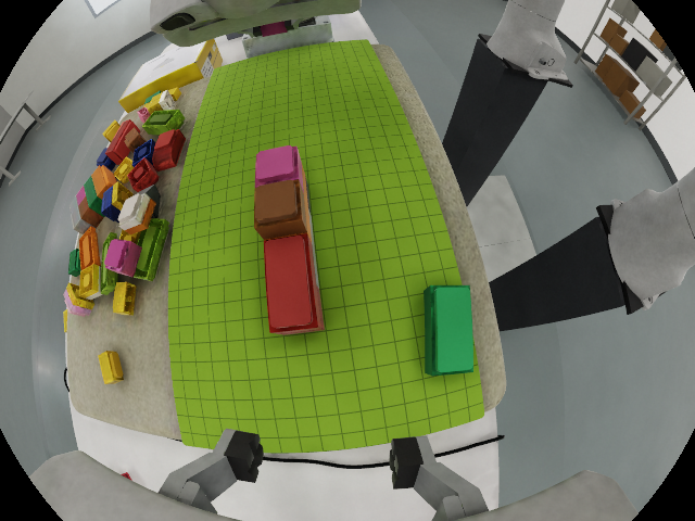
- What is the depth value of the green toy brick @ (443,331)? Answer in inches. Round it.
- The estimated depth of the green toy brick @ (443,331) from the camera is 7 inches.
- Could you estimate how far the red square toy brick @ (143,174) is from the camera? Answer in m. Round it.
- From the lens, the red square toy brick @ (143,174) is about 0.24 metres away.
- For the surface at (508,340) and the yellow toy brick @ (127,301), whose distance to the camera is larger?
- Comparing the yellow toy brick @ (127,301) and the surface at (508,340), the more distant object is the surface at (508,340).
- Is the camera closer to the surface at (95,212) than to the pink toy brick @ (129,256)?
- no
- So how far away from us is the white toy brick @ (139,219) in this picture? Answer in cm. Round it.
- The distance between the lens and the white toy brick @ (139,219) is 20 centimetres.
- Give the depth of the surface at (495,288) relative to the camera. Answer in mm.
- Relative to the camera, the surface at (495,288) sits at a depth of 629 millimetres.
